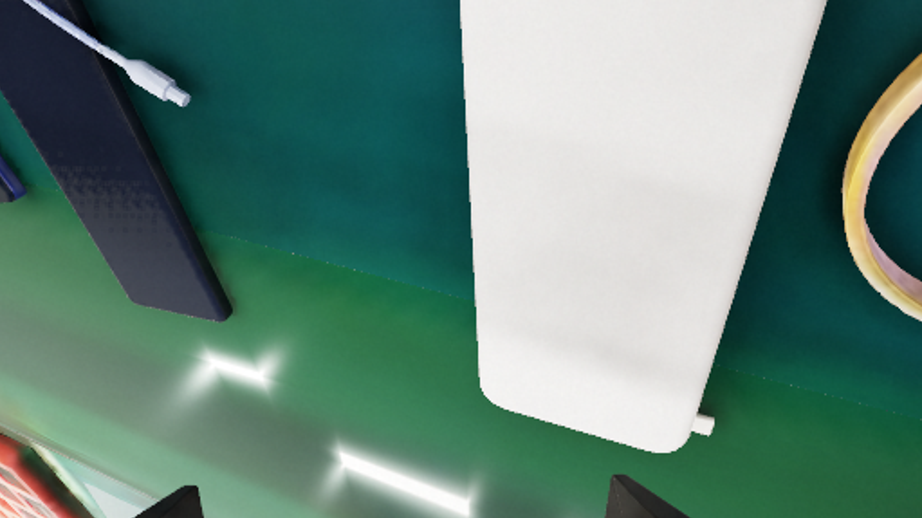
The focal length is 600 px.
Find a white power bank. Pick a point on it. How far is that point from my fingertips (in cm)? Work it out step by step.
Where the fingertips would meet: pixel (403, 502), depth ≈ 13.2 cm
White power bank: pixel (576, 240), depth ≈ 15.6 cm
Ahead = object depth − fingertip depth = 15.6 − 13.2 = 2.4 cm
Right of the fingertips ≈ 4.4 cm
Down from the fingertips ≈ -5.9 cm
Total distance = √(ahead² + right² + down²) = √(2.4² + 4.4² + (-5.9)²) = 7.7 cm
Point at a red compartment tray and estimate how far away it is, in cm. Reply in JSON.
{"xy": [55, 490], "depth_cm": 71.4}
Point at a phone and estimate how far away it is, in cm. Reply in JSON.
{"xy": [132, 185], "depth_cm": 26.2}
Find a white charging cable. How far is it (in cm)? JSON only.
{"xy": [179, 96], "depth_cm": 21.4}
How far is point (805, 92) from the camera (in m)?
0.14
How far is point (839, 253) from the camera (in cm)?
15.9
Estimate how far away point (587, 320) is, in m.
0.17
